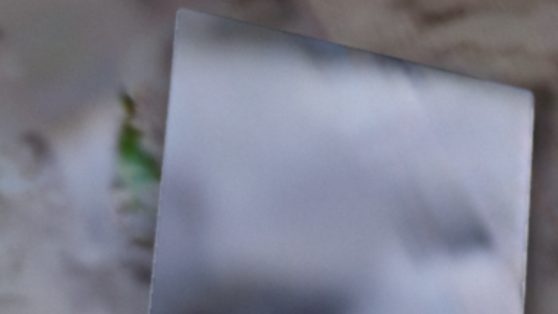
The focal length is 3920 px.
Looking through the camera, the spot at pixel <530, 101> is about 52.7 centimeters away.
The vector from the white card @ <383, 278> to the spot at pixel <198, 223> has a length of 2.6 centimeters.
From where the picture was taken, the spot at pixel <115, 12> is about 54.2 centimeters away.
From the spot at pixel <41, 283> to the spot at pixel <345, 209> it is 4.1 centimeters.
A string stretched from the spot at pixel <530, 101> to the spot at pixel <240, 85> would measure 3.9 centimeters.
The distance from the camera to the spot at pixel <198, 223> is 51.6 centimeters.
